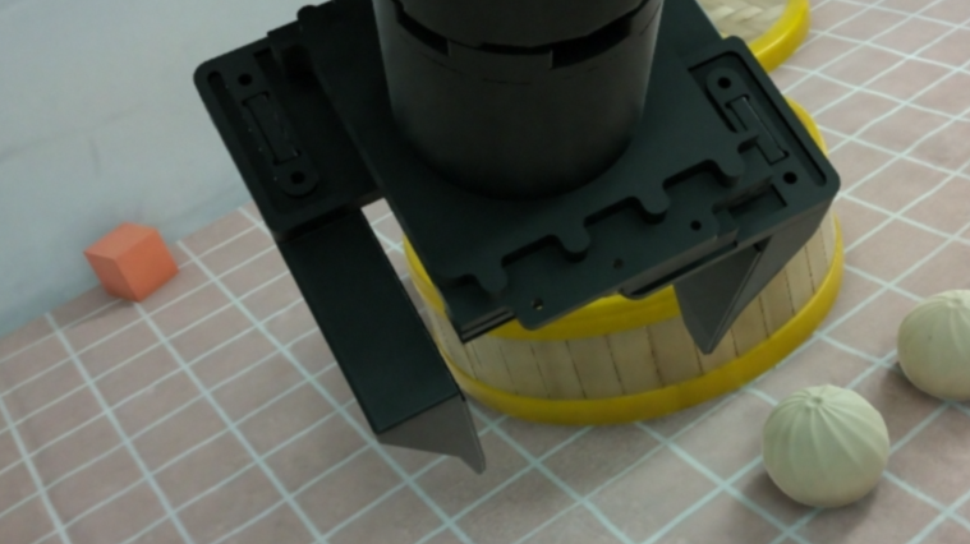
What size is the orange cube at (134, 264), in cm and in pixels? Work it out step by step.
Real span ≈ 5.0 cm
Opposite edges: (113, 229), (151, 293)
Apparent span = sqrt((151 - 113)^2 + (293 - 229)^2) = 74 px
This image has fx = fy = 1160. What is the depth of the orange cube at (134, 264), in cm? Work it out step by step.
Distance = focal length * real span / apparent span = 1160 * 5.0 / 74 = 78.4 cm
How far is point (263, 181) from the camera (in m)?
0.27
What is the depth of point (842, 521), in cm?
46.0
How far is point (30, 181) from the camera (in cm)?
73.9
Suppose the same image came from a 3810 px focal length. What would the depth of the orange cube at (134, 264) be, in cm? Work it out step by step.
Distance = focal length * real span / apparent span = 3810 * 5.0 / 74 = 257.4 cm
